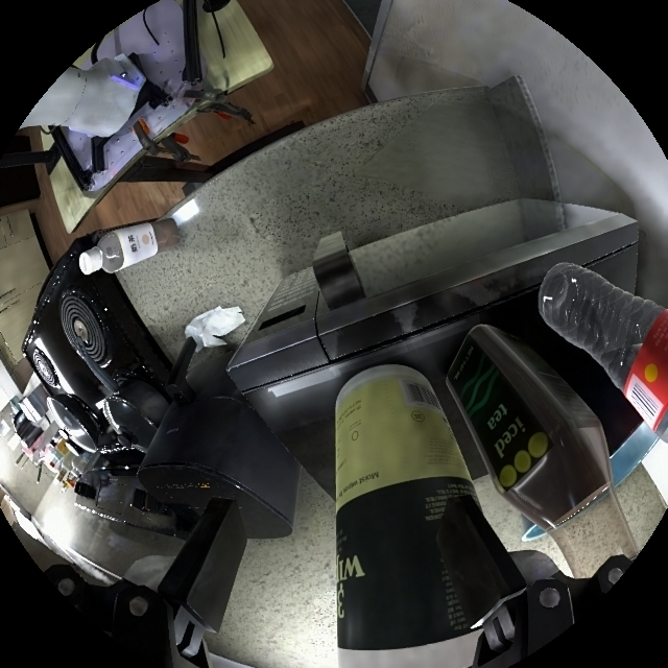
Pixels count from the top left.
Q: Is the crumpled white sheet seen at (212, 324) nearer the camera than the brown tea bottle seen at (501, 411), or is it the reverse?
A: the brown tea bottle
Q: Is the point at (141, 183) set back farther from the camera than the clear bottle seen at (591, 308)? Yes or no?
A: Yes
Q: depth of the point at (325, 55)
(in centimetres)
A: That's 74.7 centimetres.
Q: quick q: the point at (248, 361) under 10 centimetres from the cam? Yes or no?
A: No
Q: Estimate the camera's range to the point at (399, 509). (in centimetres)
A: The camera is 9.5 centimetres from the point at (399, 509).
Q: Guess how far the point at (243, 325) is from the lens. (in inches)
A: Its depth is about 19.6 inches.
